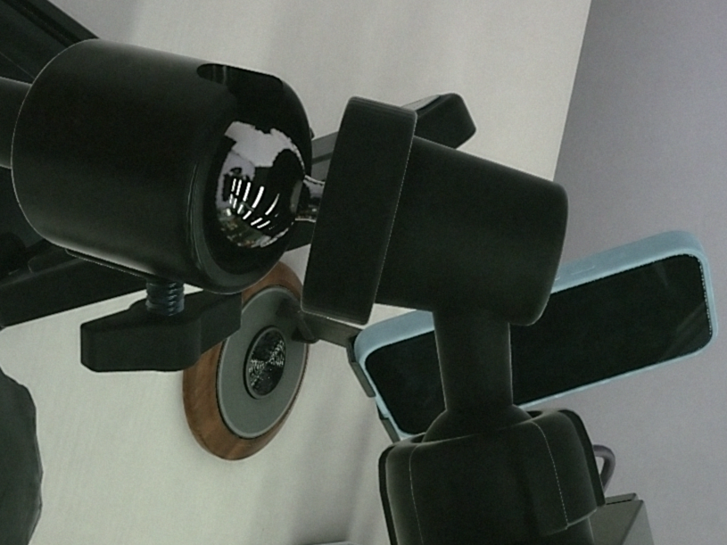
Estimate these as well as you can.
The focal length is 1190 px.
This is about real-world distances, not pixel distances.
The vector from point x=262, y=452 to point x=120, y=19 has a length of 232 mm.
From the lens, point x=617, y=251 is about 479 mm away.
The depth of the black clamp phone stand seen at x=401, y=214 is 136 mm.
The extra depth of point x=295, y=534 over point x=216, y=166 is 490 mm.
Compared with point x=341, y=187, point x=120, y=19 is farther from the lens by 316 mm.
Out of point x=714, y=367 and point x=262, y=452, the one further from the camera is point x=714, y=367.
